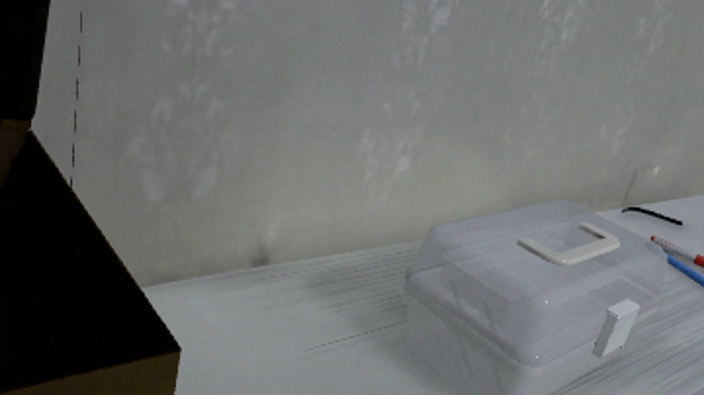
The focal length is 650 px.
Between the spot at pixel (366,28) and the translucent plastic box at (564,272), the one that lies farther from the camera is the spot at pixel (366,28).
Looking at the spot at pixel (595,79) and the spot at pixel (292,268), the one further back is the spot at pixel (595,79).
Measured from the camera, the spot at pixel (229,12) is 0.558 m away.
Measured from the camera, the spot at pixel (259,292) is 0.659 m away.
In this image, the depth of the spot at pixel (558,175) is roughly 1.050 m.
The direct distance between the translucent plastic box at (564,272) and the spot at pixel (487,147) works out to 0.364 m.
